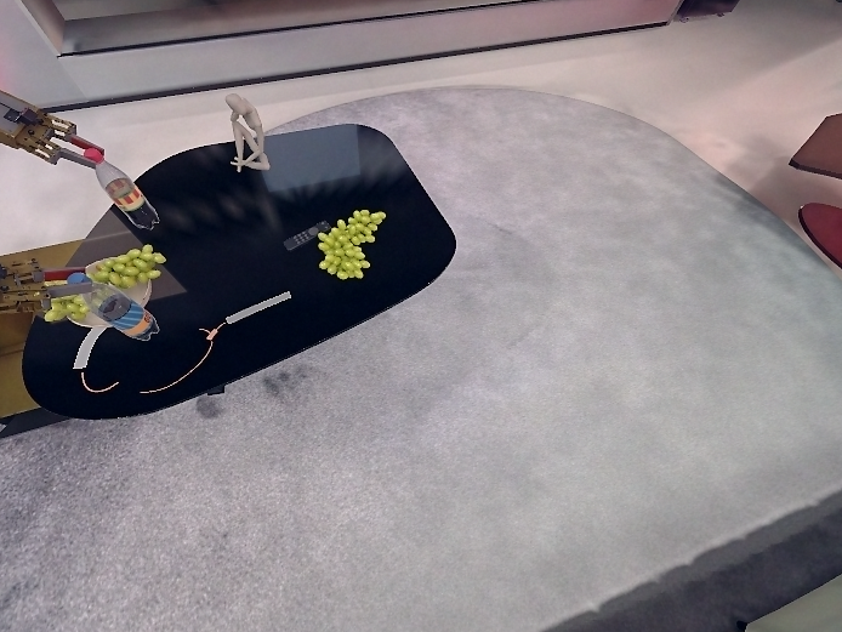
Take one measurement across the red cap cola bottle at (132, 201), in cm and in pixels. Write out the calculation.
Real size ~ 19.3 cm
Endpoints: (97, 162), (152, 224)
Size in pixels = sqrt((152 - 97)**2 + (224 - 162)**2) = 83 px
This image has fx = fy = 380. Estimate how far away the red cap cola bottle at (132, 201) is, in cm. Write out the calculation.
Distance = focal length * real size / size in pixels = 380 * 19.3 / 83 = 88.4 cm
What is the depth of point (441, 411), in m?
1.247
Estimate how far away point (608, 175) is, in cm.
180.3
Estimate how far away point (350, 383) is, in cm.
127.4
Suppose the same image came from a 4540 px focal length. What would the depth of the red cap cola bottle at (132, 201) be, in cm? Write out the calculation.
Distance = focal length * real size / size in pixels = 4540 * 19.3 / 83 = 1055.7 cm
